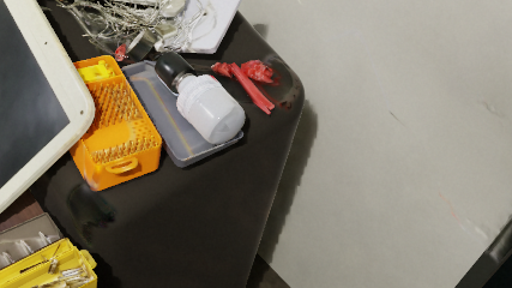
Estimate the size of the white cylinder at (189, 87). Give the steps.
Physical span ≈ 13.9 cm
Edges: (159, 57), (236, 134)
Span in pixels = √((236 − 159)² + (134 − 57)²) = 109 px
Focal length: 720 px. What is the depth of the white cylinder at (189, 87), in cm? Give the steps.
Distance = focal length × physical span ÷ span in pixels = 720 × 13.9 ÷ 109 = 91.8 cm
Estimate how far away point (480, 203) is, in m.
1.111
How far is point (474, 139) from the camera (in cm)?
105.8
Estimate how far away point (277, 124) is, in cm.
95.9
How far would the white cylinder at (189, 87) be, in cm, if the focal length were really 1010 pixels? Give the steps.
Distance = focal length × physical span ÷ span in pixels = 1010 × 13.9 ÷ 109 = 128.8 cm
